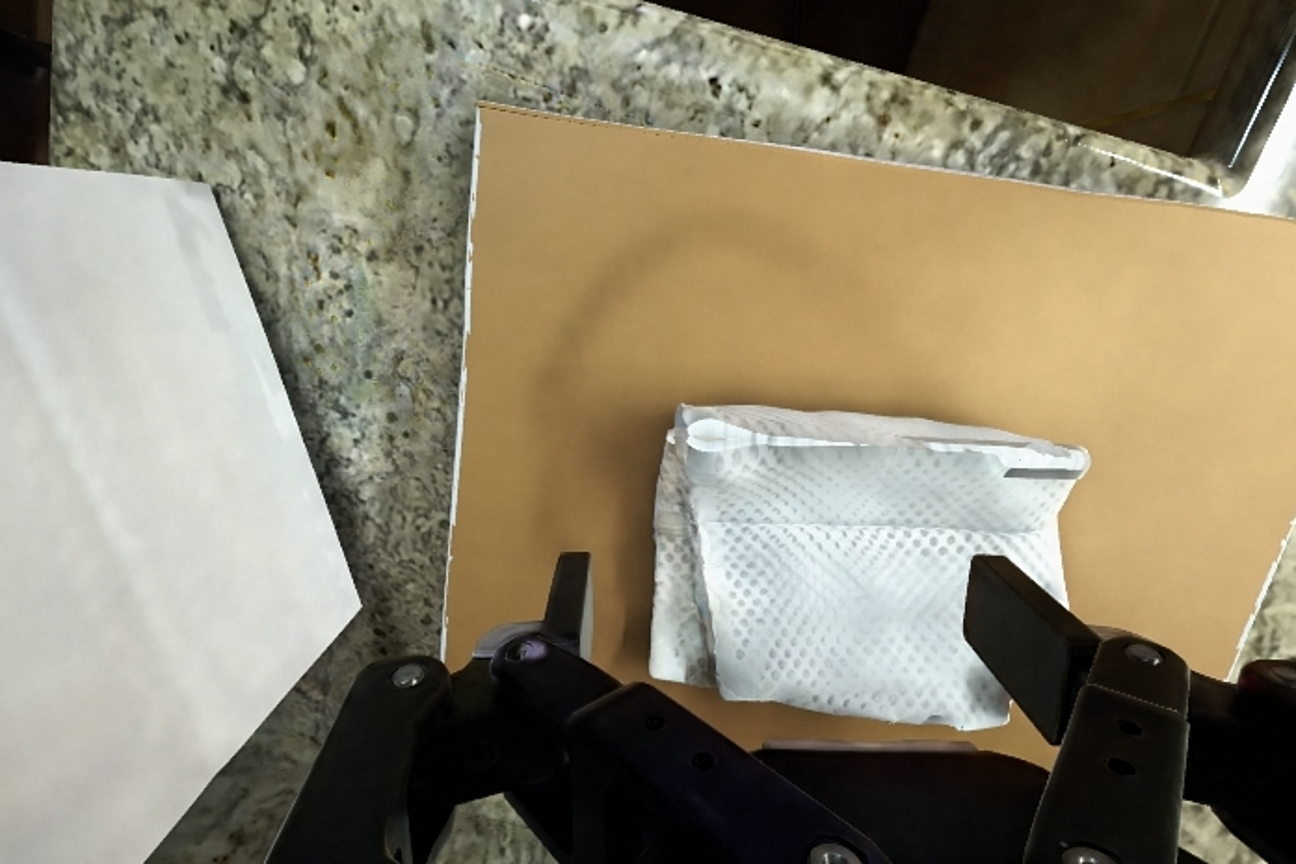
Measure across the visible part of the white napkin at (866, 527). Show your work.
Real size: about 14.1 cm
Edge pixels: (841, 715), (881, 416)
Size in the image = sqrt((881 - 841)^2 + (715 - 416)^2) = 302 px
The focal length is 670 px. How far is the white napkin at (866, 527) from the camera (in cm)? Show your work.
Depth = focal length * real size / size in the image = 670 * 14.1 / 302 = 31.3 cm
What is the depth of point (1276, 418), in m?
0.31
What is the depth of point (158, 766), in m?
0.23
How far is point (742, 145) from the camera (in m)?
0.29
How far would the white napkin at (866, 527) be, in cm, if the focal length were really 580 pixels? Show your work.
Depth = focal length * real size / size in the image = 580 * 14.1 / 302 = 27.1 cm
